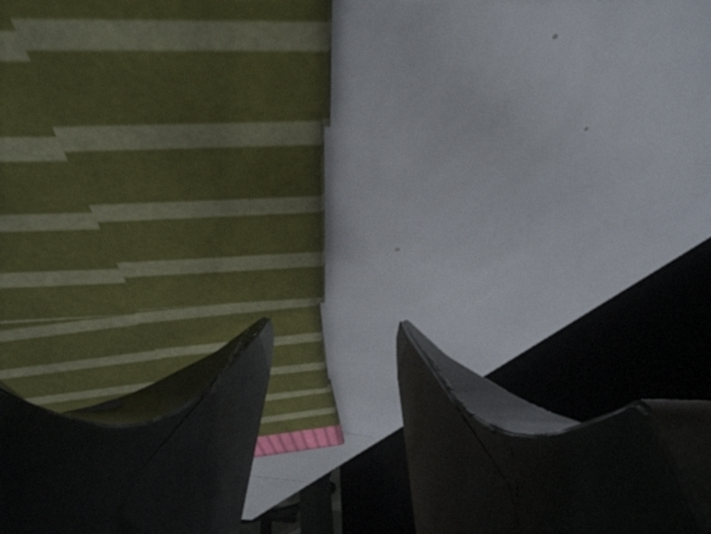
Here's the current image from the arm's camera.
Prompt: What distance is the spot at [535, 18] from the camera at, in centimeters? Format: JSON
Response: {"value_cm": 11.8}

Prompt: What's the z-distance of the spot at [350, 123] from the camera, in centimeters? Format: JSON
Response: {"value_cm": 13.5}

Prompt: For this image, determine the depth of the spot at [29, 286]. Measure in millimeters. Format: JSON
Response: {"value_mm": 162}

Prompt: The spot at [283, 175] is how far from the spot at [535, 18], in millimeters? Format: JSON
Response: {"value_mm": 80}

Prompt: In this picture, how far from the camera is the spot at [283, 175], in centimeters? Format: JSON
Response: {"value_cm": 13.9}

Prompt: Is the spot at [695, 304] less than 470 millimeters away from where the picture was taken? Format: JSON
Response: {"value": false}

